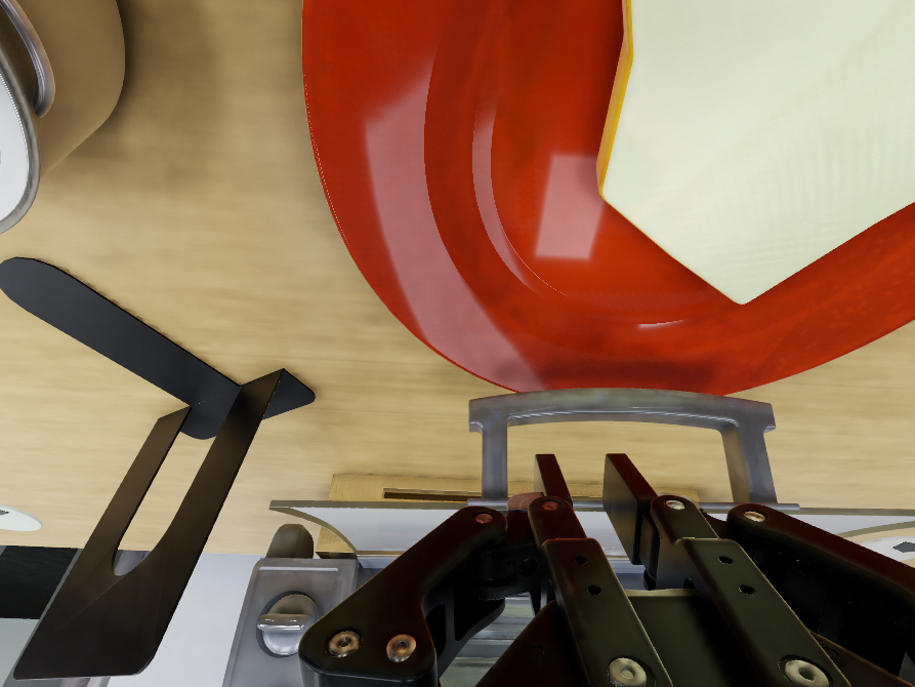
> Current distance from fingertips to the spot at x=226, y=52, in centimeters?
18.3
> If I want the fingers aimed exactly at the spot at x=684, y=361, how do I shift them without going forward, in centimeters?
6.6 to the right, then 3.0 up
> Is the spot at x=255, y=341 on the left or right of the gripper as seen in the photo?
left
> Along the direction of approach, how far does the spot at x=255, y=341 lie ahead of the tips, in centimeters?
9.1
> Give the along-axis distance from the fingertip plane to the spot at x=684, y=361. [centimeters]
7.3
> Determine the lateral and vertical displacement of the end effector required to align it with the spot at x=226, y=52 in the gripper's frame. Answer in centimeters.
11.7 to the left, then 14.0 up
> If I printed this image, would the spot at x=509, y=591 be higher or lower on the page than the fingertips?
lower
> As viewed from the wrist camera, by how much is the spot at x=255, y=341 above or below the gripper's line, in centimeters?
3.7 up
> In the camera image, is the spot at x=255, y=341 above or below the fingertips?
above
